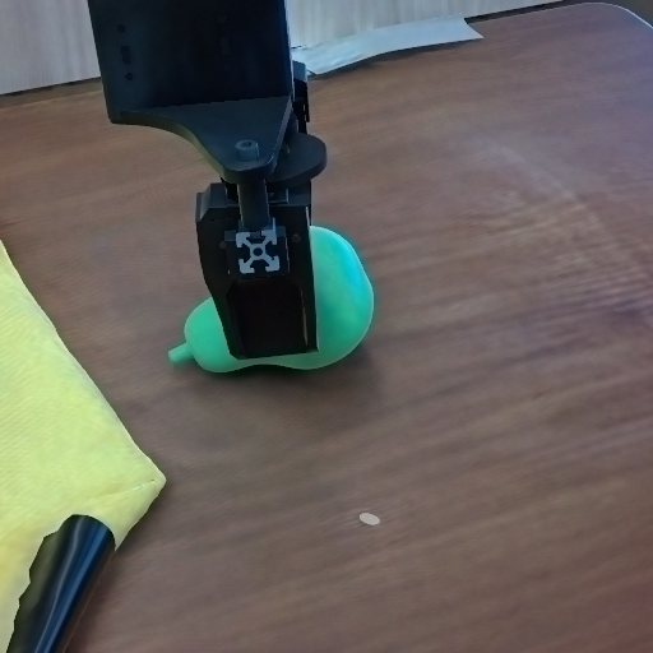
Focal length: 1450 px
The depth of point (430, 245) is 47.0 cm.
In this image, the depth of point (125, 1) is roughly 34.0 cm.
In the comparison between point (302, 179) and point (413, 381), the closer to the camera is point (302, 179).
